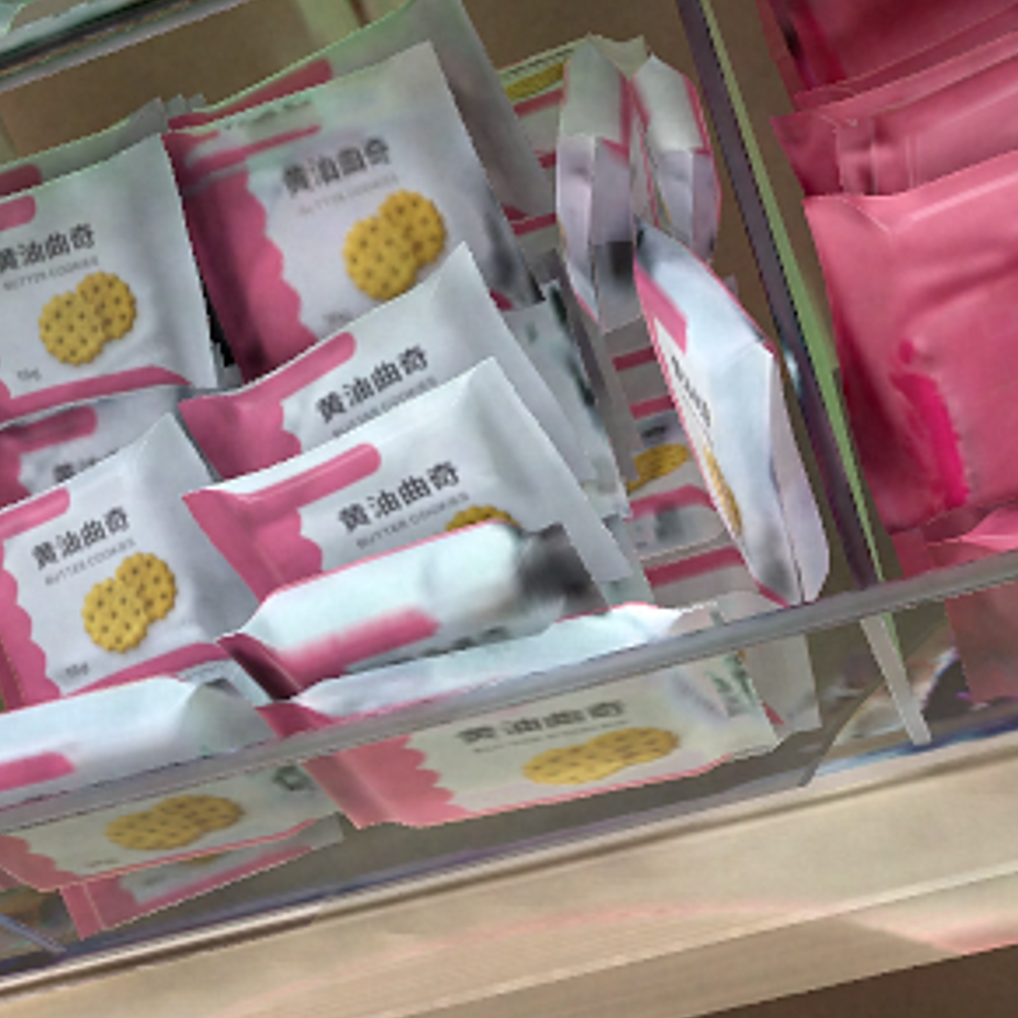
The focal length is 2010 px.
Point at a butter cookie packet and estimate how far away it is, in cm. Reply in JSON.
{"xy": [344, 617], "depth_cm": 38.7}
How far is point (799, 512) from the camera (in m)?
0.371
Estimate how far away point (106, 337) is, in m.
0.447
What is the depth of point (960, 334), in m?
0.353
